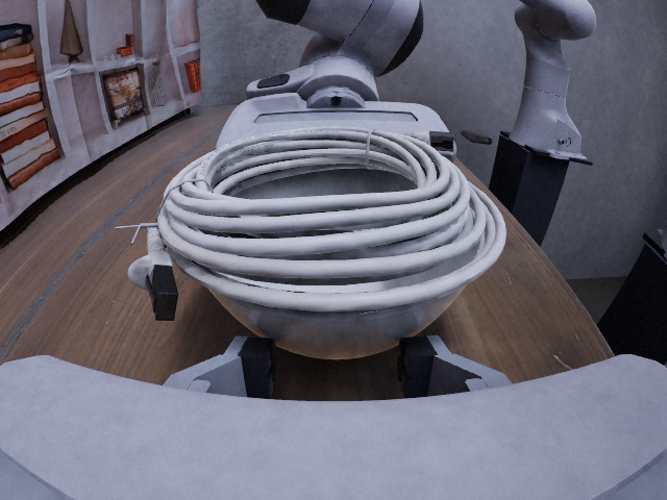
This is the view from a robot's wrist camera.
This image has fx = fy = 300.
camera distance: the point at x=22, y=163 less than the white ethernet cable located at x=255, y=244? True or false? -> false
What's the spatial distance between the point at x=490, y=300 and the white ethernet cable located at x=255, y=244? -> Straight line: 18 cm.
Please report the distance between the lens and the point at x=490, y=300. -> That's 19 cm.
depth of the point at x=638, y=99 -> The depth is 83 cm.
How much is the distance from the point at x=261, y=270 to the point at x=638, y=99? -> 190 cm
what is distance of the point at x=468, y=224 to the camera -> It's 12 cm away.
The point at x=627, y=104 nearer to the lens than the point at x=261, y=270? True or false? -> false
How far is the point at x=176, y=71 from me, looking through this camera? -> Around 73 cm.
